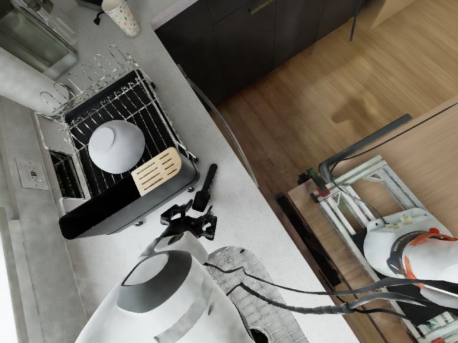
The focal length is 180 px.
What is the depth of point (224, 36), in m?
1.044
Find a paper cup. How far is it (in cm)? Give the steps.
Pixel: (127, 19)
Endpoints: (115, 21), (129, 8)
Apparent size = sqrt((129 - 115)^2 + (21 - 8)^2) = 19 px
Actual size ≈ 7.3 cm
Distance from the camera = focal length * actual size / apparent size = 180 * 7.3 / 19 = 69.2 cm
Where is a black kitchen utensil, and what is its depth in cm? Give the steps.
Pixel: (204, 198)
Endpoints: (198, 210), (213, 163)
Apparent size = sqrt((213 - 198)^2 + (210 - 163)^2) = 49 px
Actual size ≈ 14.9 cm
Distance from the camera = focal length * actual size / apparent size = 180 * 14.9 / 49 = 54.7 cm
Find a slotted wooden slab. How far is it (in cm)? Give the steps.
Pixel: (169, 168)
Endpoints: (136, 184), (179, 156)
Apparent size = sqrt((179 - 136)^2 + (184 - 156)^2) = 51 px
Actual size ≈ 11.0 cm
Distance from the camera = focal length * actual size / apparent size = 180 * 11.0 / 51 = 38.8 cm
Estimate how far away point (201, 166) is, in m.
0.579
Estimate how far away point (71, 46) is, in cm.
77.9
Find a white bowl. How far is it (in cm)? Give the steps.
Pixel: (113, 140)
Endpoints: (104, 170), (128, 122)
Apparent size = sqrt((128 - 104)^2 + (170 - 122)^2) = 54 px
Actual size ≈ 14.5 cm
Distance from the camera = focal length * actual size / apparent size = 180 * 14.5 / 54 = 48.3 cm
